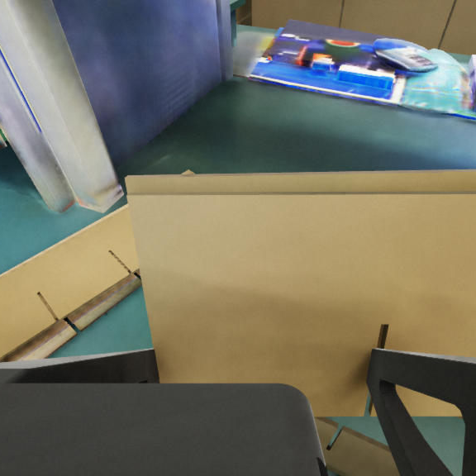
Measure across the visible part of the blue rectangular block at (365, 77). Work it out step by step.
Real size ≈ 12.1 cm
Edges: (338, 72), (392, 83)
Apparent size = √((392 − 338)² + (83 − 72)²) = 55 px
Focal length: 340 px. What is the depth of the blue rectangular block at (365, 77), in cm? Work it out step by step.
Distance from the camera = focal length × real size ÷ apparent size = 340 × 12.1 ÷ 55 = 74.8 cm
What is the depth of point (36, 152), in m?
0.427
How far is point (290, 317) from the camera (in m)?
0.123
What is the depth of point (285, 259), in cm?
11.2
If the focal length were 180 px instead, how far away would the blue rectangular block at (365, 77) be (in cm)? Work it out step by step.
Distance from the camera = focal length × real size ÷ apparent size = 180 × 12.1 ÷ 55 = 39.6 cm
